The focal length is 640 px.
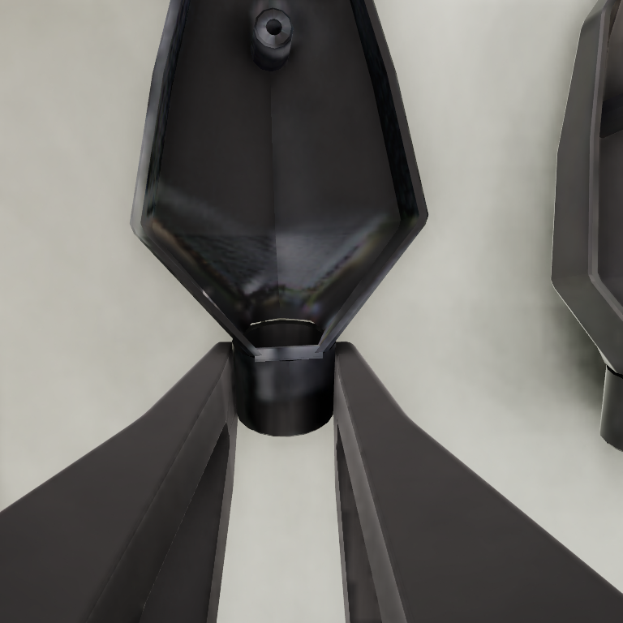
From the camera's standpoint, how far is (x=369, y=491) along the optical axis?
2.59 inches

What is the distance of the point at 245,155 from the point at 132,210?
2.7 cm

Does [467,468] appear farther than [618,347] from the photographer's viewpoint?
No

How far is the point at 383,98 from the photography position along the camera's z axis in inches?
4.19

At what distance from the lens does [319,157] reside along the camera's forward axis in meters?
0.117

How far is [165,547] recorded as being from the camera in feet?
0.225

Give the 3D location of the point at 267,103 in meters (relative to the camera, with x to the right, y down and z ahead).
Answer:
(-0.008, -0.038, 0.117)

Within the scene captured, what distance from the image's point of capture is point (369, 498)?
0.066 m

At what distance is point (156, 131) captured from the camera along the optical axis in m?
0.100

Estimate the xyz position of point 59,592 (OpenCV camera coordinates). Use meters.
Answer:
(-0.019, 0.022, 0.050)

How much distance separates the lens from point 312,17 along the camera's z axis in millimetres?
110

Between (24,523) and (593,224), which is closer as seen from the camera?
(24,523)

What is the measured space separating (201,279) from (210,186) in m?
0.017

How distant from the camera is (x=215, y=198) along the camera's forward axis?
115 mm

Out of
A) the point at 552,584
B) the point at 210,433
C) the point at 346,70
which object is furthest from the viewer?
the point at 346,70

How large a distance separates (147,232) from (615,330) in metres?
0.081

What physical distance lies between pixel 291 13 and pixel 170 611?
0.098 m
